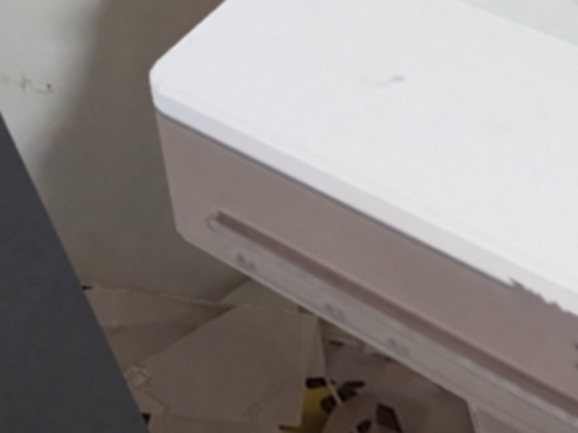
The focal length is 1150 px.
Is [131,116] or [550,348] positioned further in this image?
[131,116]

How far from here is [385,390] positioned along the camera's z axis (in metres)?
1.061

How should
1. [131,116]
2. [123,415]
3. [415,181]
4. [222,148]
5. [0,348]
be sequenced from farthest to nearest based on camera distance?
[131,116], [123,415], [0,348], [222,148], [415,181]

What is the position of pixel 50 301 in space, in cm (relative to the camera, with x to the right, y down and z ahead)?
(-10.3, 3.6, 49.9)

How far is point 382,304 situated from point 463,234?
0.150 feet

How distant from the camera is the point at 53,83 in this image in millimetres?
961

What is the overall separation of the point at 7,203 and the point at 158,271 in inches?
23.84

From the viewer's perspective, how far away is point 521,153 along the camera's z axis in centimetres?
26.3

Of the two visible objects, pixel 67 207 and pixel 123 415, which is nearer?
pixel 123 415

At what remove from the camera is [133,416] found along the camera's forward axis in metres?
0.625

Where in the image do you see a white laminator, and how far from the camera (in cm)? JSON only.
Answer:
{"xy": [426, 133], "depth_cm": 26.9}

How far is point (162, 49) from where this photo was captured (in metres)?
0.922

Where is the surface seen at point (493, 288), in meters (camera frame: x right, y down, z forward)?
(0.046, 0.016, 0.259)

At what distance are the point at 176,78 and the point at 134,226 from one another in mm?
742

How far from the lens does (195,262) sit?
1024mm

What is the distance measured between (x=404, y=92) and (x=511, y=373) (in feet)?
0.235

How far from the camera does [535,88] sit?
0.277 meters

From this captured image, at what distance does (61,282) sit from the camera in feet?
1.627
